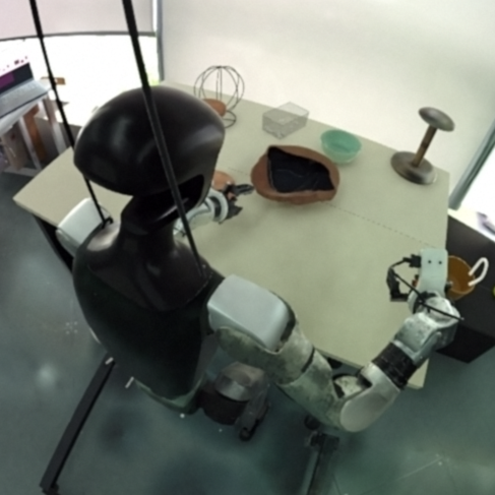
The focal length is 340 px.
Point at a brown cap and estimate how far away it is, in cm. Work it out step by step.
Location: (288, 183)
Edge pixels: (252, 167), (339, 182)
Size in pixels = sqrt((339 - 252)**2 + (182 - 167)**2) = 88 px
Physical size ~ 23.1 cm
Depth = focal length * physical size / size in pixels = 340 * 23.1 / 88 = 89.3 cm
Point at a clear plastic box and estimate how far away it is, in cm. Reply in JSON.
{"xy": [270, 121], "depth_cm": 105.2}
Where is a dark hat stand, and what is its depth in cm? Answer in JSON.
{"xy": [412, 169], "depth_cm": 106.2}
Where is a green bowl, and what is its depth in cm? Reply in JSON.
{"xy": [342, 148], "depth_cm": 108.2}
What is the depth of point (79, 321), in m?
1.388
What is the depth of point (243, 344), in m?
0.354
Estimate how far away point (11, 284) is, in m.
1.424
